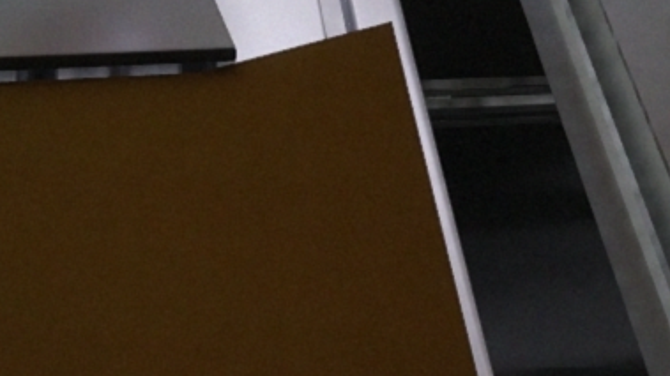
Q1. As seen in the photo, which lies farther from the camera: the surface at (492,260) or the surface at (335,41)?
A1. the surface at (492,260)

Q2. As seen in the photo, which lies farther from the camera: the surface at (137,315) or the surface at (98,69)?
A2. the surface at (98,69)

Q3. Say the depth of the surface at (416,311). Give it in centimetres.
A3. 16 centimeters

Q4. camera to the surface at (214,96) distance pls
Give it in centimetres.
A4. 18 centimeters

